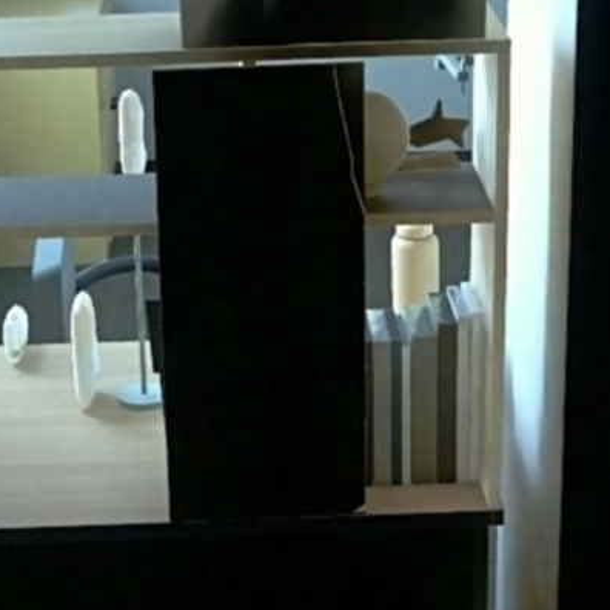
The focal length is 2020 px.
### What's the distance to the book at (x=407, y=408) from the camera position?
[a] 2.0m [b] 0.8m [c] 1.3m [d] 3.3m
d

### camera to the surface at (x=153, y=487) distance pls
[a] 3.3m [b] 2.1m
a

### Could you estimate how far the surface at (x=573, y=48) is from the camera?
[a] 3.0m [b] 8.0m [c] 4.9m [d] 1.8m
a

### Tell me how far into the scene the surface at (x=122, y=102) sits, measured from the camera.
[a] 3.5m [b] 5.4m
a

### Please tell me the depth of the surface at (x=261, y=541) as seen from the camera.
[a] 1.7m [b] 6.1m [c] 3.2m
c

### What distance separates the surface at (x=512, y=336) from the camera?
[a] 3.7m [b] 7.0m
a

